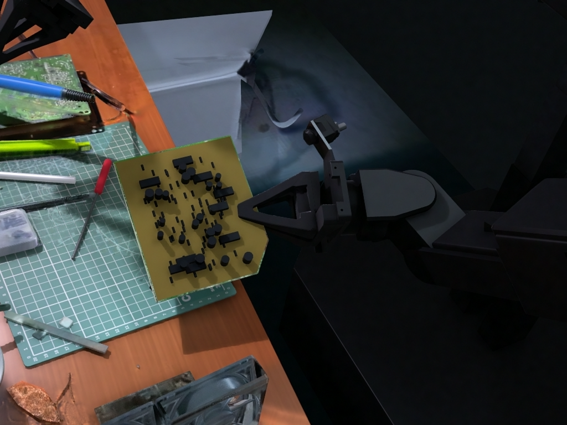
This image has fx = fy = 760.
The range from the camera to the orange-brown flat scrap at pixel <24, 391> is 26.5 inches.
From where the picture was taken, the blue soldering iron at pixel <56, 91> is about 33.3 inches away.
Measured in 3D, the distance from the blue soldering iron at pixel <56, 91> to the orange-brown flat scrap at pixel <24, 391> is 13.4 inches.
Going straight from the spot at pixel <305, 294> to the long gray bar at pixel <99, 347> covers 31.1 inches.
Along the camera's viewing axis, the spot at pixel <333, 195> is 30.3 inches out.
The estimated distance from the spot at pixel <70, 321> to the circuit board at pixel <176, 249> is 4.8 inches.
